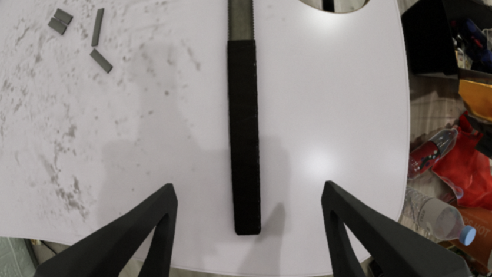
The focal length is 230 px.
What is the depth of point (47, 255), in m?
0.44
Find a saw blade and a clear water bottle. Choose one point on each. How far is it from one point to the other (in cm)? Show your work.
Saw blade: at (249, 149), depth ≈ 14.6 cm
Clear water bottle: at (432, 212), depth ≈ 29.9 cm
Difference in the image plane ≈ 31.9 cm
Depth difference = 29.9 - 14.6 = 15.3 cm
Straight-line distance = sqrt(difference in the image plane^2 + depth difference^2) = sqrt(31.9^2 + 15.3^2) = 35.4 cm
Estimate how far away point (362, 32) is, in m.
0.14
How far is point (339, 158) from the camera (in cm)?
15.2
